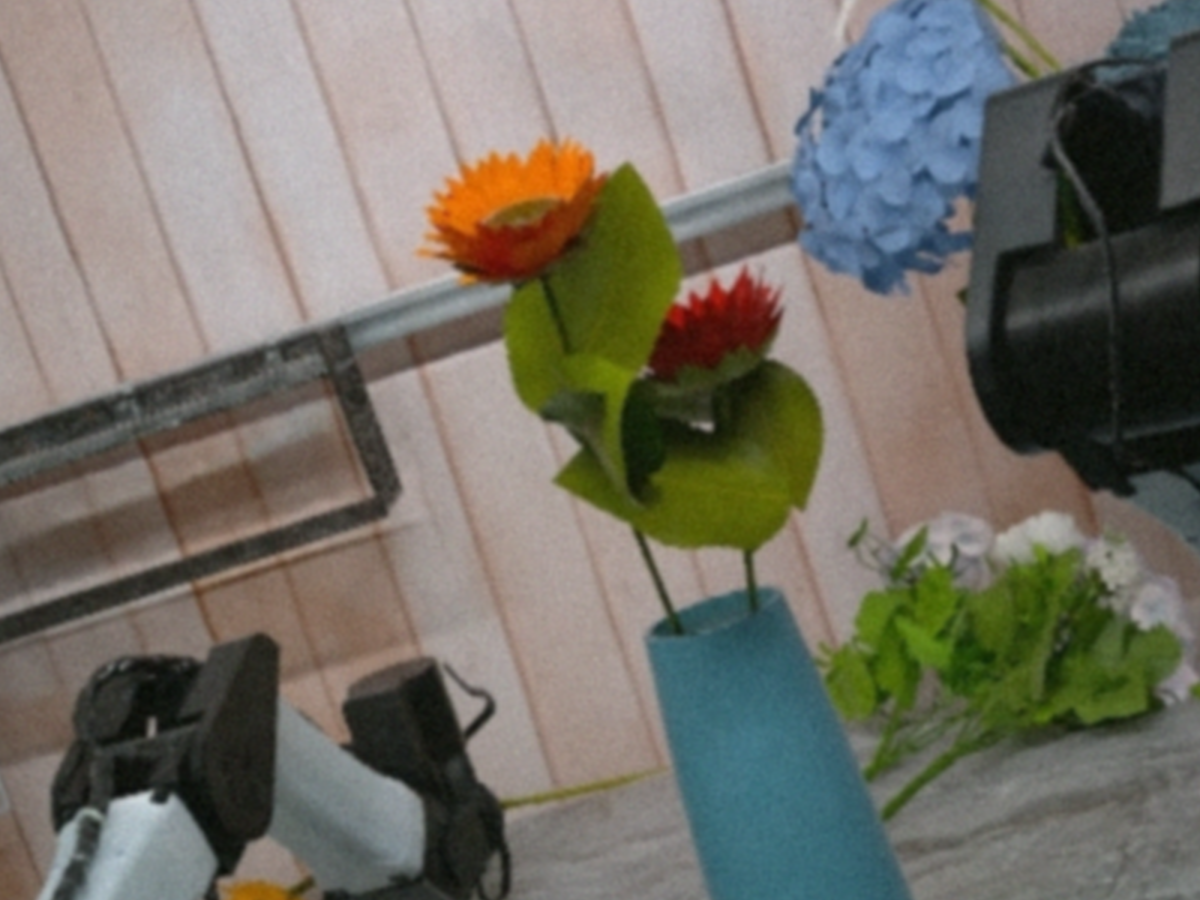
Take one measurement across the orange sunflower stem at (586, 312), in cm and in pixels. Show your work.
True span ≈ 9.1 cm
Edge pixels: (508, 368), (676, 249)
Span in pixels = √((676 - 508)² + (368 - 249)²) = 206 px
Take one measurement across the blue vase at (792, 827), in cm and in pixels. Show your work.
True span ≈ 8.6 cm
Edge pixels: (699, 859), (874, 801)
Span in pixels = √((874 - 699)² + (859 - 801)²) = 184 px
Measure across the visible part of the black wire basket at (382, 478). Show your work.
True span ≈ 13.9 cm
Edge pixels: (96, 399), (158, 590)
Span in pixels = √((158 - 96)² + (590 - 399)²) = 201 px
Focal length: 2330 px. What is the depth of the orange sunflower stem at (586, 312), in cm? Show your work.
Distance from the camera = focal length · true span / span in pixels = 2330 · 9.1 / 206 = 102.9 cm
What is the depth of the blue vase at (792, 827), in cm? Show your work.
Distance from the camera = focal length · true span / span in pixels = 2330 · 8.6 / 184 = 108.9 cm
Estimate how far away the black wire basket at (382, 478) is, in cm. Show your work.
Distance from the camera = focal length · true span / span in pixels = 2330 · 13.9 / 201 = 161.1 cm
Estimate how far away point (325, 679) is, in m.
1.701
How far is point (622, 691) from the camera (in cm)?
169.3
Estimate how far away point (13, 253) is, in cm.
165.3
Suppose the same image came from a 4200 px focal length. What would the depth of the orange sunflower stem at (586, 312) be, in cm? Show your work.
Distance from the camera = focal length · true span / span in pixels = 4200 · 9.1 / 206 = 185.5 cm
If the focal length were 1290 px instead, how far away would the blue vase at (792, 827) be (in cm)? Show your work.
Distance from the camera = focal length · true span / span in pixels = 1290 · 8.6 / 184 = 60.3 cm
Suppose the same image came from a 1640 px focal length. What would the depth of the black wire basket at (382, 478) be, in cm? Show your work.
Distance from the camera = focal length · true span / span in pixels = 1640 · 13.9 / 201 = 113.4 cm
